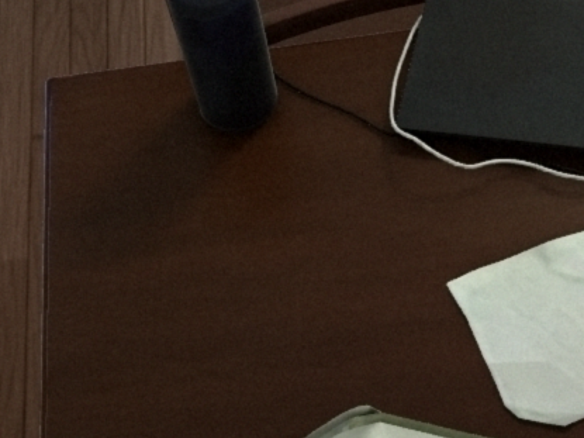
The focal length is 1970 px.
The depth of the black laptop at [524, 75] is 183 cm.
The camera sees the white napkin at [580, 352] at a depth of 168 cm.
From the viewpoint of this photo, the dark cylinder speaker at [235, 59] is 178 cm away.
A string stretched from the white napkin at [580, 352] to the dark cylinder speaker at [235, 59] would measure 40 cm.
From where the picture was taken, the spot at [524, 431] is about 165 cm away.
